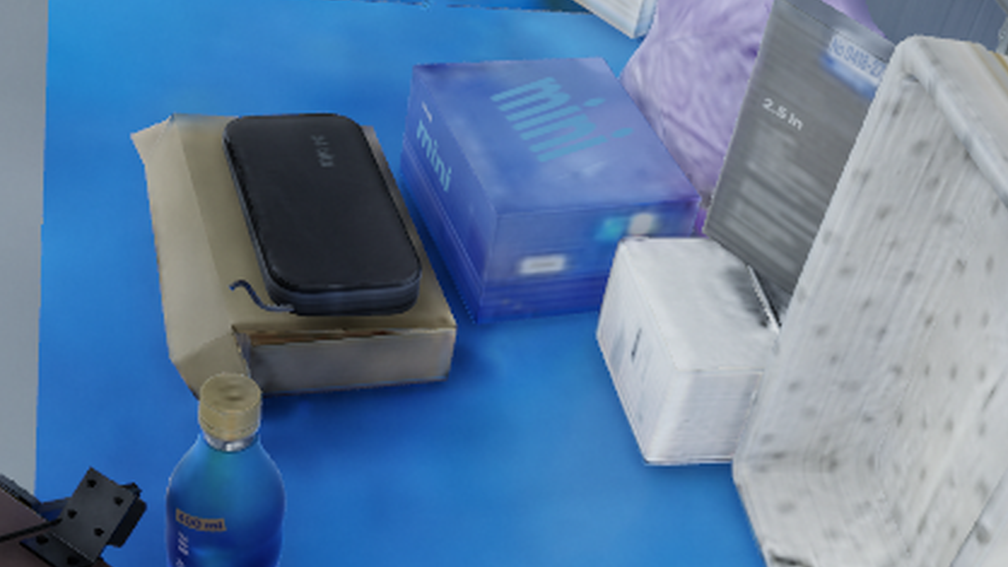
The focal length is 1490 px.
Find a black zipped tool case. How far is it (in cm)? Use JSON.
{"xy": [317, 215], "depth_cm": 103.7}
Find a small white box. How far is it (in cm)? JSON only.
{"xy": [690, 382], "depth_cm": 98.2}
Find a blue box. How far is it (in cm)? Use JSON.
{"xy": [553, 213], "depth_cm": 105.5}
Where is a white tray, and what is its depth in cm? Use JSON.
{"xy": [878, 442], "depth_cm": 101.2}
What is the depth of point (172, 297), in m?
1.016
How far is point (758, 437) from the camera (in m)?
1.010
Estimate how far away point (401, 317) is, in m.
1.019
